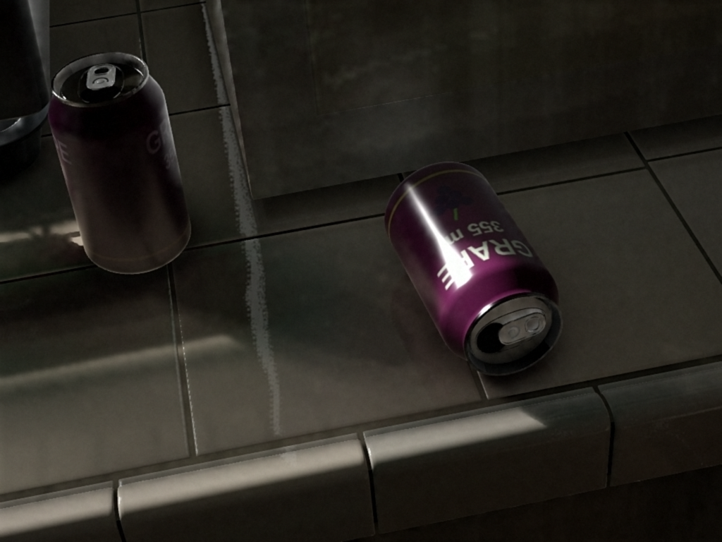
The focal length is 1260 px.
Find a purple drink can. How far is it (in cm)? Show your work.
Location: (110, 127)
Opposite edges: (91, 54), (151, 270)
Apparent size = sqrt((151 - 91)^2 + (270 - 54)^2) = 224 px
True size ≈ 13.0 cm
Distance = focal length * true size / apparent size = 1260 * 13.0 / 224 = 73.1 cm
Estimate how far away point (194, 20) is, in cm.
99.3
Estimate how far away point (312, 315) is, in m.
0.72
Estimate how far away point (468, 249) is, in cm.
65.3
